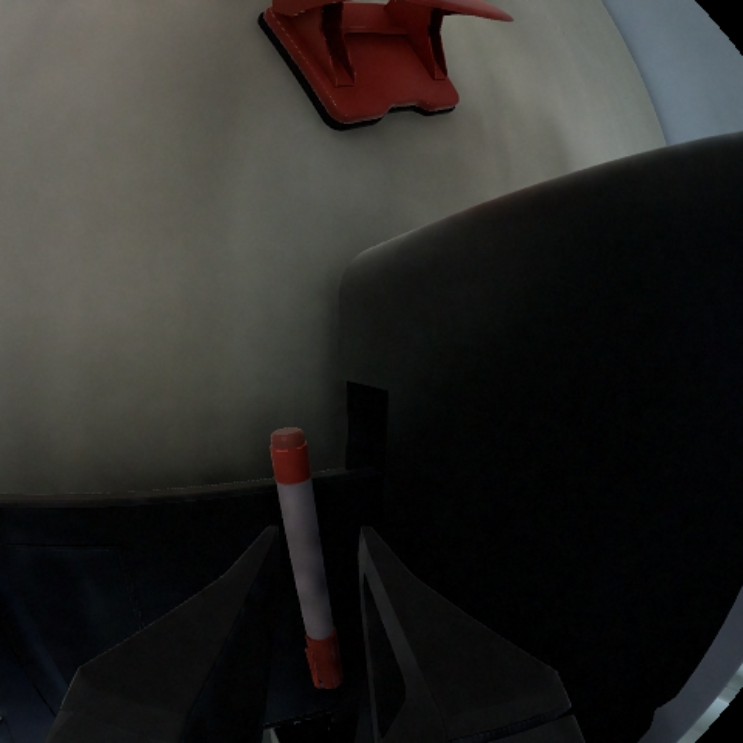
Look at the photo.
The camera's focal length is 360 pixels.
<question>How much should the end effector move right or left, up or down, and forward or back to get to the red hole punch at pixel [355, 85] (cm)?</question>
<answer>1.8 right; 17.7 up; 10.5 forward</answer>
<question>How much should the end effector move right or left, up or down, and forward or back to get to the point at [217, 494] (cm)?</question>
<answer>3.7 left; 0.2 up; 1.9 forward</answer>
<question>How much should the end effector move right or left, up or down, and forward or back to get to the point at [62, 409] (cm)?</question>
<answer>10.8 left; 2.8 up; 3.1 forward</answer>
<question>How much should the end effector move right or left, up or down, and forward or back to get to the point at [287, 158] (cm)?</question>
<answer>1.6 left; 13.1 up; 9.5 forward</answer>
